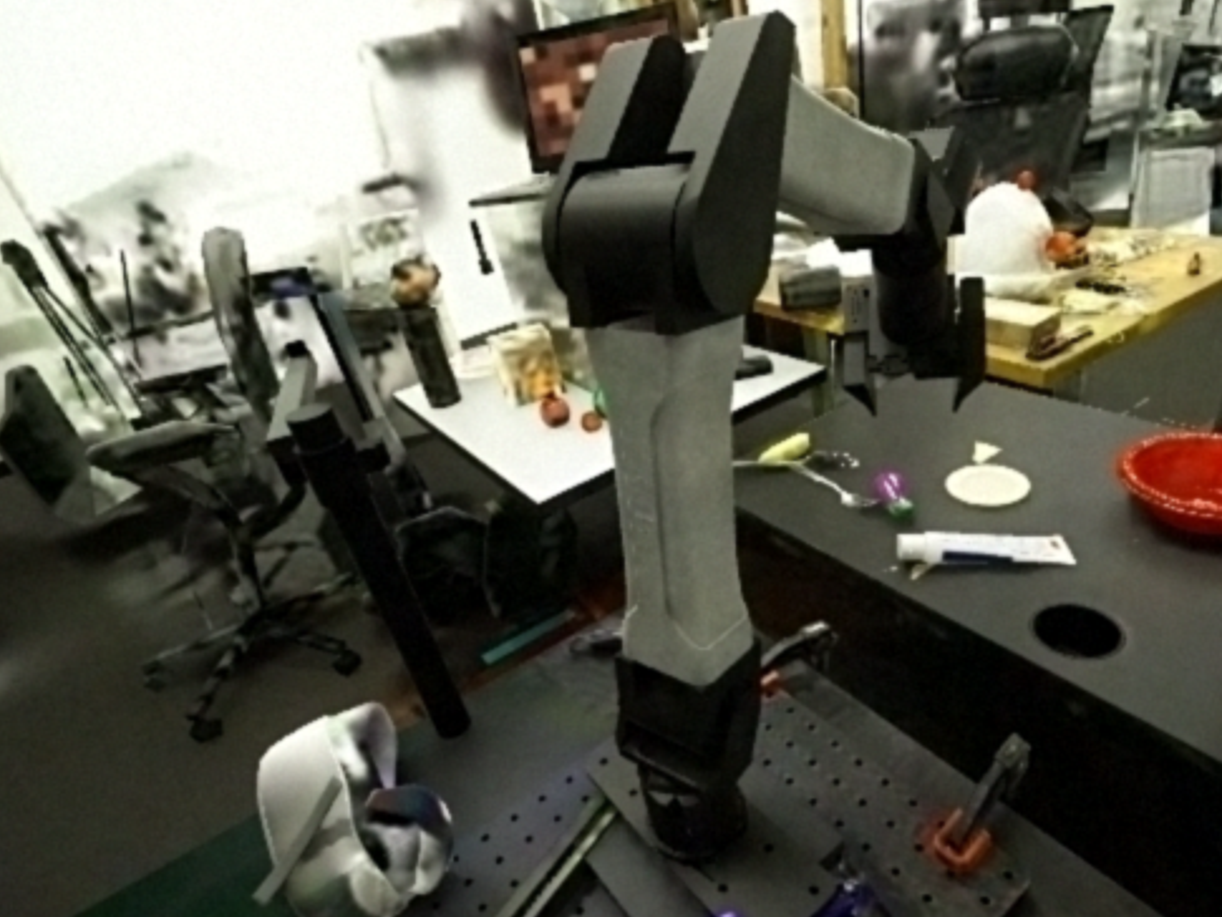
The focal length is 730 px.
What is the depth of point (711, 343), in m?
0.336
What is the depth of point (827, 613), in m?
0.908
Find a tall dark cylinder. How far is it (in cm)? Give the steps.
Position in the image: (424, 351)
Edge pixels: (410, 254), (436, 408)
Span in pixels = sqrt((436 - 410)^2 + (408 - 254)^2) = 156 px
Actual span: about 32.9 cm
Depth = focal length * actual span / span in pixels = 730 * 32.9 / 156 = 154.0 cm
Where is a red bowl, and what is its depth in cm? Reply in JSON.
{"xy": [1190, 479], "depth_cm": 83.9}
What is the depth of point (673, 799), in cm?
45.0
